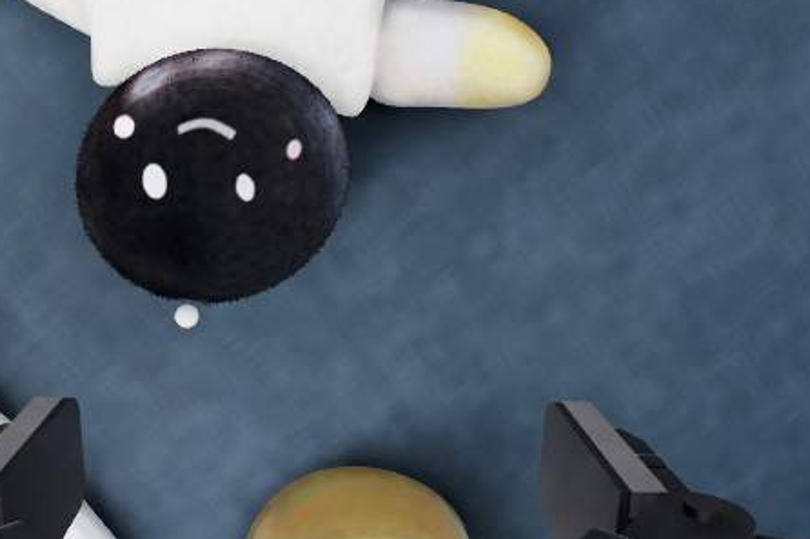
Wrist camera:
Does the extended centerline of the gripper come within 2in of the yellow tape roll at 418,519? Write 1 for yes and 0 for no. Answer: 0
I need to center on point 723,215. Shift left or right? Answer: right
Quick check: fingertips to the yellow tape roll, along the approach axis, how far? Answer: around 4.3in
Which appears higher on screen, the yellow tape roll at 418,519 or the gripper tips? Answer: the gripper tips
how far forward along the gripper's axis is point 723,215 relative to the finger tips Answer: around 5.6in
